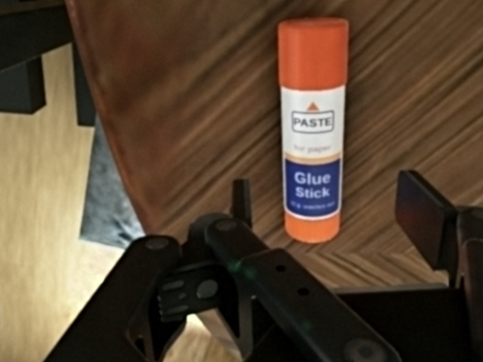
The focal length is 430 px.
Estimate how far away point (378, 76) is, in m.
0.195
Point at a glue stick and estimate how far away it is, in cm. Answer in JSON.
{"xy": [308, 145], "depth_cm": 17.8}
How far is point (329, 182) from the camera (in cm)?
18.6
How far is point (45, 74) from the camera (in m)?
1.191
